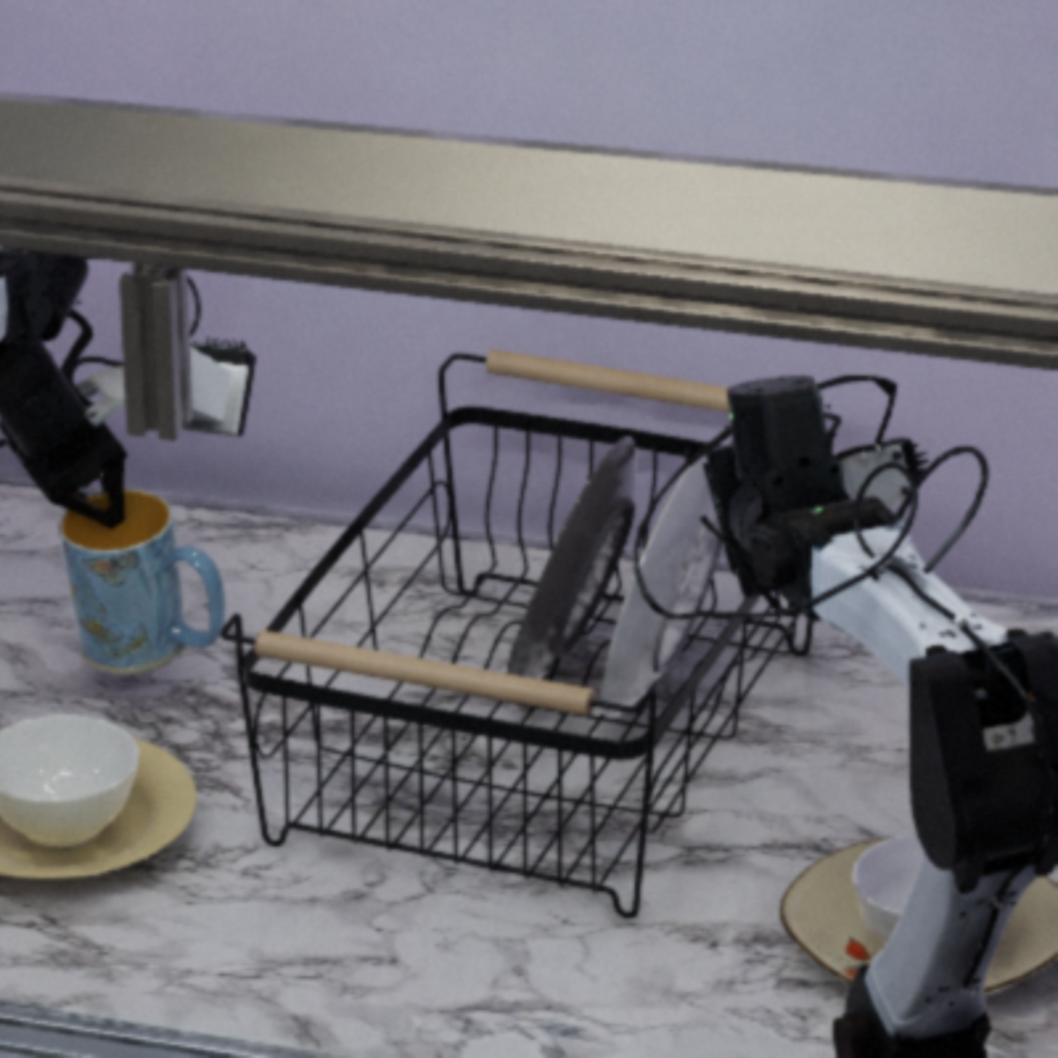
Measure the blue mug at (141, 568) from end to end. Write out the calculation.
Physical span ≈ 13.6 cm
Edges: (129, 489), (158, 668)
Span in pixels = sqrt((158 - 129)^2 + (668 - 489)^2) = 181 px
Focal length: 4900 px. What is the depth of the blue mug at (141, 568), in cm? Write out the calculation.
Depth = focal length * physical span / span in pixels = 4900 * 13.6 / 181 = 368.2 cm
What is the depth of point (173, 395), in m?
2.702
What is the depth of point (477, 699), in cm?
370.5
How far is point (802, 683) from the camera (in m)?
3.705
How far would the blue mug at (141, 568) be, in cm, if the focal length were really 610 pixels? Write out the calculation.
Depth = focal length * physical span / span in pixels = 610 * 13.6 / 181 = 45.8 cm
